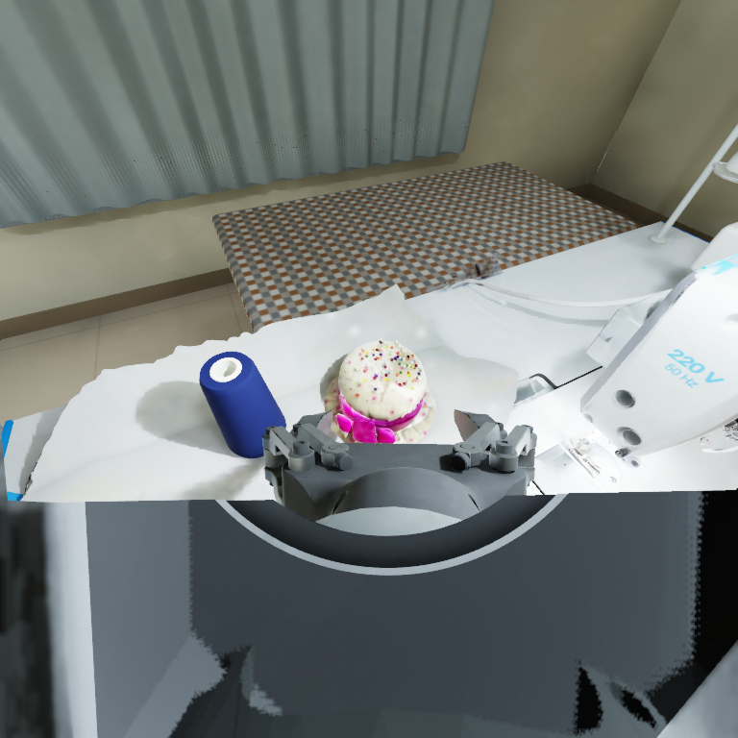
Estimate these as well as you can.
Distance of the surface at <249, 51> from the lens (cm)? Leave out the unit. 118.9
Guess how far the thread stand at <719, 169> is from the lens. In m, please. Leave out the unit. 0.521
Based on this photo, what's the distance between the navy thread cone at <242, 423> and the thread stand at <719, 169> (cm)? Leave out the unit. 79.8
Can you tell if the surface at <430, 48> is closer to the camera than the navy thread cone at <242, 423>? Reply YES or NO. NO
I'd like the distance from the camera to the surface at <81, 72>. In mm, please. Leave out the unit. 1063
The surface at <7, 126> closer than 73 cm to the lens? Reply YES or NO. NO
